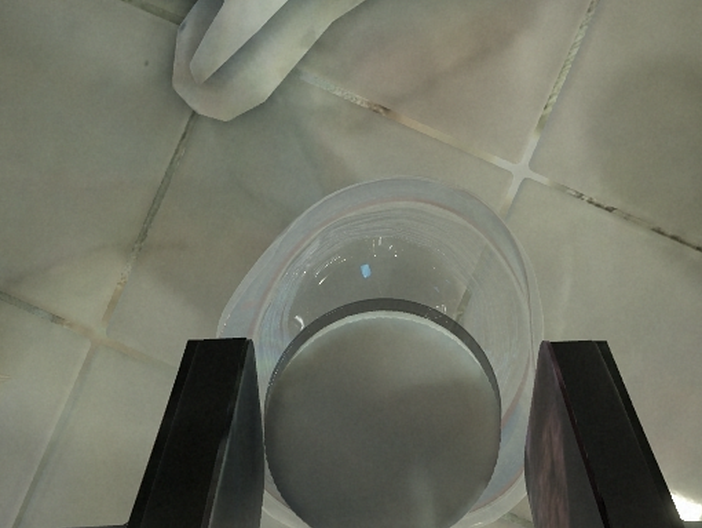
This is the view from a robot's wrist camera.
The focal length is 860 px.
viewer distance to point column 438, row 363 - 4 in
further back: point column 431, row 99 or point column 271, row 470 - point column 431, row 99
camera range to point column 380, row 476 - 4 in
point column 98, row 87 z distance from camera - 12 in
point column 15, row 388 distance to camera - 12 in
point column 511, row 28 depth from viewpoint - 12 in
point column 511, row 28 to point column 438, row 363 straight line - 9 in
